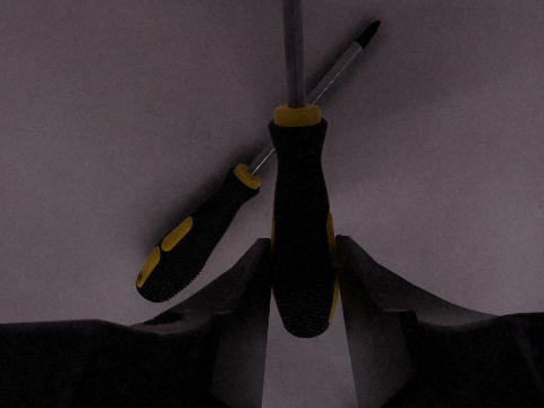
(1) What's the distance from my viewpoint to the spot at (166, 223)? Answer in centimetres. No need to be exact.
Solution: Roughly 22 centimetres.
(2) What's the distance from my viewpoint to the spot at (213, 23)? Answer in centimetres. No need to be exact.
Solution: Roughly 17 centimetres.
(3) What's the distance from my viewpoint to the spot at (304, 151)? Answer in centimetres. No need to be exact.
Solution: Roughly 11 centimetres.
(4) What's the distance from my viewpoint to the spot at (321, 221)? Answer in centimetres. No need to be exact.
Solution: Roughly 13 centimetres.
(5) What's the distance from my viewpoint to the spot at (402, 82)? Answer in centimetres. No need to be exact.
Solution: Roughly 17 centimetres.
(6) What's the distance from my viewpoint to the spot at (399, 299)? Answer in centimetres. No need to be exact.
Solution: Roughly 8 centimetres.
